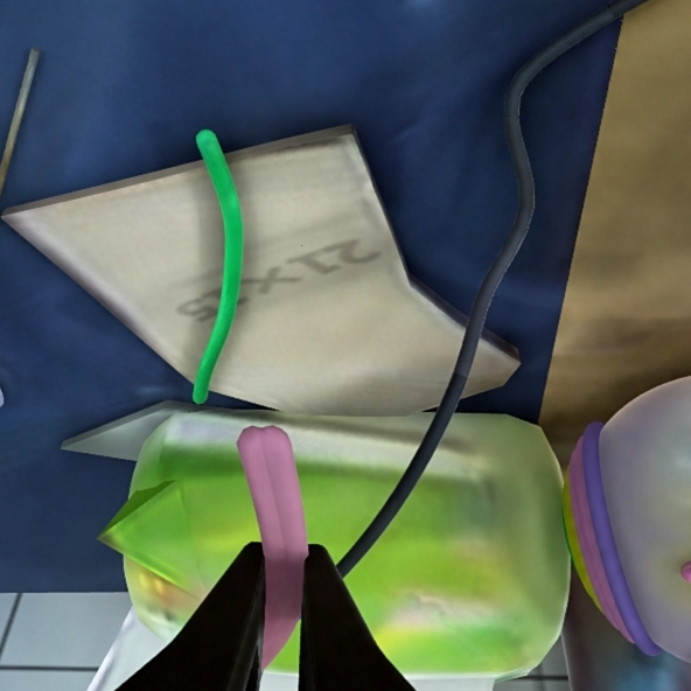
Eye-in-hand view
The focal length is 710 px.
Tell me how far it is between the pink curved strand at pixel 283,496 and the surface at 505,306. -> 0.179m
Tell me how far it is between the toothpick at pixel 6,162 and the dark grey cable at pixel 403,486. -> 0.150m
Tell me how far it is between the surface at 283,355 and the surface at 684,602. -> 0.150m
Tell me how far it is between the surface at 272,514 and the surface at 8,376. -> 0.229m
